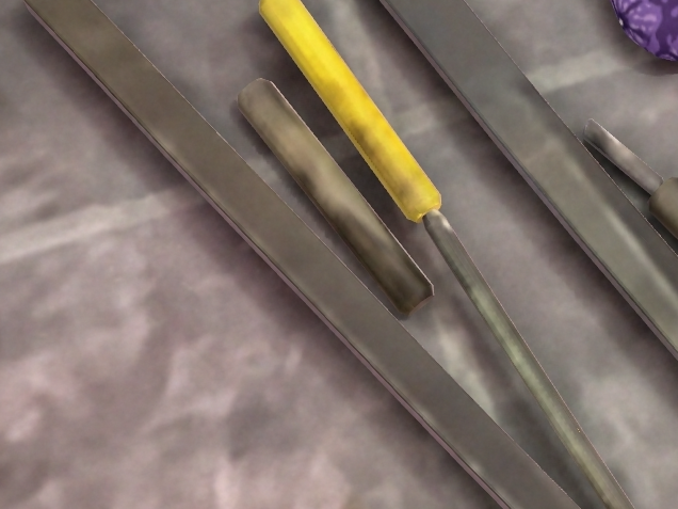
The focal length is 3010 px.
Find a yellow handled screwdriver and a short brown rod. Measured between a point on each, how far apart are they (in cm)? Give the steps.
Yellow handled screwdriver: pixel (397, 180), depth ≈ 78.8 cm
Short brown rod: pixel (416, 287), depth ≈ 79.1 cm
Gap in the image plane ≈ 2.8 cm
Depth gap = 79.1 − 78.8 = 0.3 cm
Distance = √(gap in the image plane² + depth gap²) = √(2.8² + 0.3²) = 2.8 cm
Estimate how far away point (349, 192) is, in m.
0.798
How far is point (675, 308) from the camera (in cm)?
78.1
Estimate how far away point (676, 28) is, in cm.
80.0
